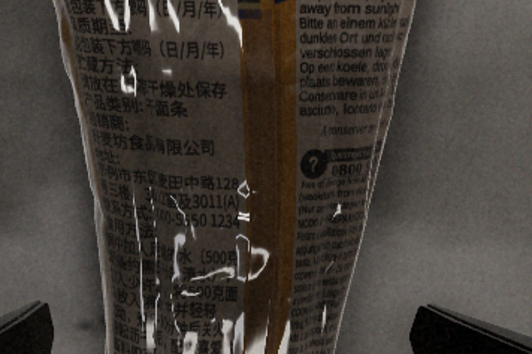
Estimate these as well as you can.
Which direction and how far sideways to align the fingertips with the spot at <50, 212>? Left: 4.4 cm
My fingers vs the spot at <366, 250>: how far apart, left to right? Right: 3.8 cm
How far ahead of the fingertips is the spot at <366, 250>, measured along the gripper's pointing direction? ~2.6 cm
